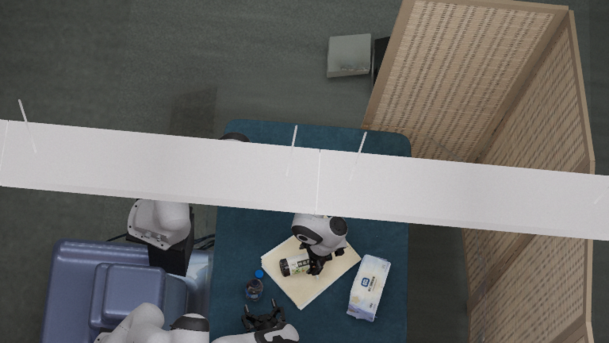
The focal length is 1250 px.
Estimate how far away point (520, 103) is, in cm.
439.7
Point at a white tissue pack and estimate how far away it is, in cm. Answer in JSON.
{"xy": [362, 306], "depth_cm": 434.7}
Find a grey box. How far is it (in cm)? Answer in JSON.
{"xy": [354, 52], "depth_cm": 558.2}
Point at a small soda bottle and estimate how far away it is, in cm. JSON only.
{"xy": [251, 290], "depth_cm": 432.1}
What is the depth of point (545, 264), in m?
4.041
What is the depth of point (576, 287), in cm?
363.1
